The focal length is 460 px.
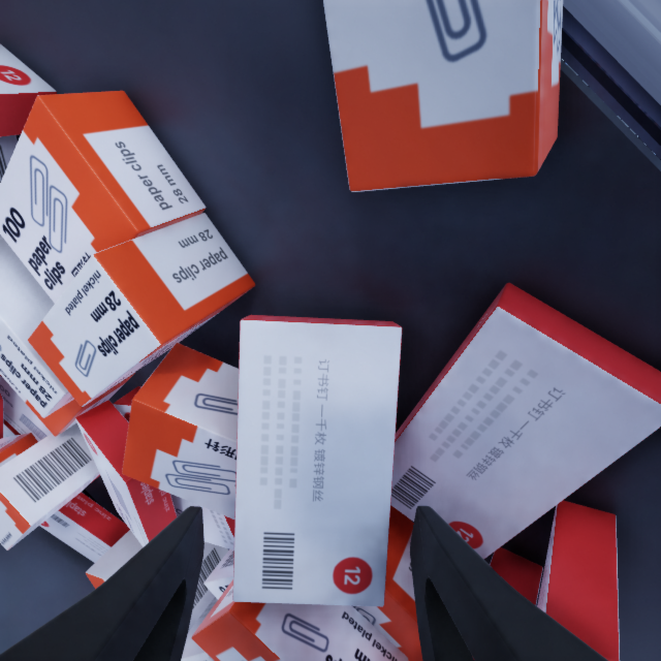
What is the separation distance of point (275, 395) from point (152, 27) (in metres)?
0.09

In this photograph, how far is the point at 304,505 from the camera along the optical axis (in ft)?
0.35

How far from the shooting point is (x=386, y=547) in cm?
10.8

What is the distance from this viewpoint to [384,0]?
52 millimetres

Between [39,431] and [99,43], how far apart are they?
0.577 ft

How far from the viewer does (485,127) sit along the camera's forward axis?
54 millimetres

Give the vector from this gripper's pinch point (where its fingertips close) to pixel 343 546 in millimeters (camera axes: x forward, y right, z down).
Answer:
(0, 8, 5)

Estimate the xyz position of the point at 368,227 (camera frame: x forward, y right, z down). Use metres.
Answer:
(0.107, 0.009, -0.024)

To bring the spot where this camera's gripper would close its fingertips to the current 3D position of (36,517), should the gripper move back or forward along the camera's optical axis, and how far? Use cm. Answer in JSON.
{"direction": "forward", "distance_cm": 6.1}

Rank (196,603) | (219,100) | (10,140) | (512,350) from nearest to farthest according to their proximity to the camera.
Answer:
(512,350) → (219,100) → (10,140) → (196,603)

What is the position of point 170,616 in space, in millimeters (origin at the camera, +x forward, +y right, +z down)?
(92, -32, 57)

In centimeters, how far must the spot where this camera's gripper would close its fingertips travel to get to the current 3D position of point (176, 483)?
4.8

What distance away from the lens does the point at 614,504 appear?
0.361ft

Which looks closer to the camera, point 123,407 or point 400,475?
point 400,475

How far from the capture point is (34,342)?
0.13m

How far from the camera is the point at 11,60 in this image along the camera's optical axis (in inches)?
5.17

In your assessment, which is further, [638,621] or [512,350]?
[638,621]

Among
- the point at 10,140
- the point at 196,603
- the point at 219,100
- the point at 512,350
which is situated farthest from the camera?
the point at 196,603

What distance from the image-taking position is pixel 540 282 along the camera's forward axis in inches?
3.74

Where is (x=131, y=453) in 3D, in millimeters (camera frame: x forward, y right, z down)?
(131, -56, 35)

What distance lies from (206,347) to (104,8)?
0.10m

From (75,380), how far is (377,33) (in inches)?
4.61

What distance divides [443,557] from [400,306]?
5.5cm

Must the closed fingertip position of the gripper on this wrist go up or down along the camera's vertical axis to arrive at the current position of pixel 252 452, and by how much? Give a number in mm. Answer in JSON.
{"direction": "up", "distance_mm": 18}

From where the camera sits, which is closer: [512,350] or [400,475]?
[512,350]

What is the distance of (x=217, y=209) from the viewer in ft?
0.41

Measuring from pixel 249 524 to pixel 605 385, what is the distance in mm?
81
